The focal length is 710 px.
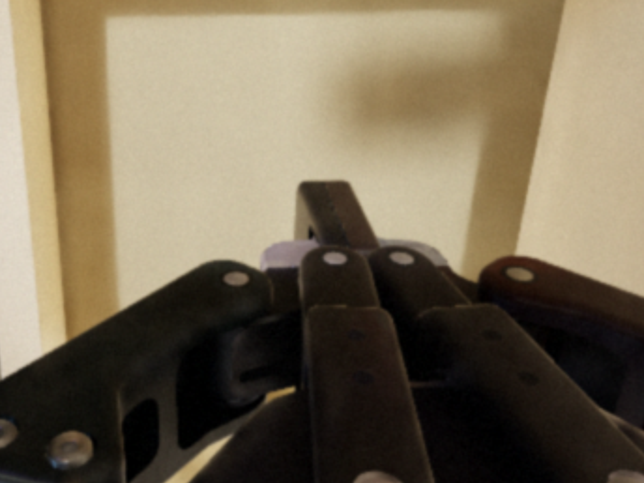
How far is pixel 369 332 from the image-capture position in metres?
0.098

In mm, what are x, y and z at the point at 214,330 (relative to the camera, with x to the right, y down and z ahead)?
(-17, 14, 109)

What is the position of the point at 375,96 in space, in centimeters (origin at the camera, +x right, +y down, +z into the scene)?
(3.0, -8.6, 43.0)

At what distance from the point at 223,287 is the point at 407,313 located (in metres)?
0.029

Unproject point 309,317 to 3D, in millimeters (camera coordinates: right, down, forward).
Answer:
(-2, 11, 102)

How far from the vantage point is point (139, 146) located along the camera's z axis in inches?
15.78

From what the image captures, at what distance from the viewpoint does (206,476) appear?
8.2cm

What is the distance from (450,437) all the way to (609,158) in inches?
8.50

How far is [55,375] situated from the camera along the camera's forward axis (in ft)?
0.297

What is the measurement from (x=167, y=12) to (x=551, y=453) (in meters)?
0.343

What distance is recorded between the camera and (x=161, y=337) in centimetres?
10.1

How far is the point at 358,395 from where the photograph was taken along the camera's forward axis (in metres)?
0.086

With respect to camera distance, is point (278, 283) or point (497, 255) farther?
point (497, 255)

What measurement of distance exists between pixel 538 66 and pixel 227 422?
1.267 feet

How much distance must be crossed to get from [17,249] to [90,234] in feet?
0.449

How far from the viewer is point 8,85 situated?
0.822ft

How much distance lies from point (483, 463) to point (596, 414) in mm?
14

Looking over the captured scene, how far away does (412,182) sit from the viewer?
0.463m

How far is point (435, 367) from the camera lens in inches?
4.07
